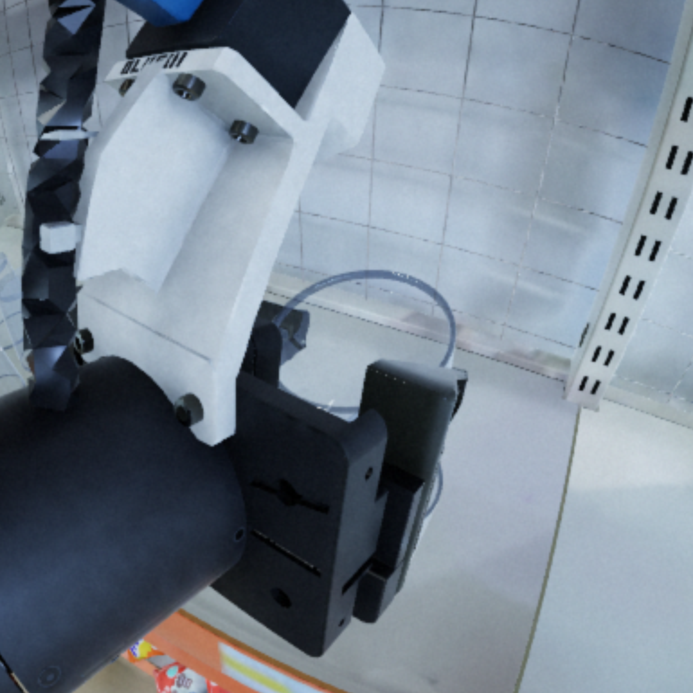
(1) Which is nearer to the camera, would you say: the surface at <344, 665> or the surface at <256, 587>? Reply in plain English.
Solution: I'd say the surface at <256, 587>.
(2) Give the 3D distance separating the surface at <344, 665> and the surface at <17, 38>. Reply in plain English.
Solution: I get 832 mm.
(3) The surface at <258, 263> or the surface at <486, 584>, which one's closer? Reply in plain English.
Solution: Going with the surface at <258, 263>.
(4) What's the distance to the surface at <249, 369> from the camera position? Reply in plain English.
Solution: Its depth is about 106 mm.
